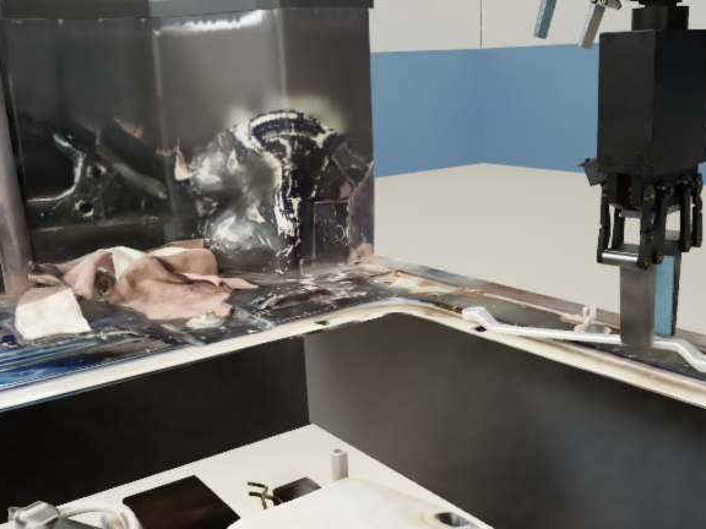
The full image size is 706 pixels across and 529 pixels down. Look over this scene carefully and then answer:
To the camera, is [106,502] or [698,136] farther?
[698,136]

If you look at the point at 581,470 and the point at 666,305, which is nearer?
the point at 666,305

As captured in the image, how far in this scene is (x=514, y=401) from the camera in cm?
86.3

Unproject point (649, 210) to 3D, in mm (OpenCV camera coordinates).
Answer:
(197, -36, 566)

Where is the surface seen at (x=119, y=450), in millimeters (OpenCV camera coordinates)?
(-287, 229, 1076)

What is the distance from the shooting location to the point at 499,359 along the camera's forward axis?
2.855 ft

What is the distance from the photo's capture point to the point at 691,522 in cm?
70.5

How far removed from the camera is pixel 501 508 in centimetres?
90.8

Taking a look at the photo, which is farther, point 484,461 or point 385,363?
point 385,363

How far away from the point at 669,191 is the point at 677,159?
0.024m

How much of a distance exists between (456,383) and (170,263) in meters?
0.336

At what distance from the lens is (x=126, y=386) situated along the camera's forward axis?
1.068 m

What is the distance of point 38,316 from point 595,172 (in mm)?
511

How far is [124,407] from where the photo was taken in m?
1.071

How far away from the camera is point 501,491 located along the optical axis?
2.962 feet

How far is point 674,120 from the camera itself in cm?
57.1

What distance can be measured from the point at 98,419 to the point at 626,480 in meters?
0.625
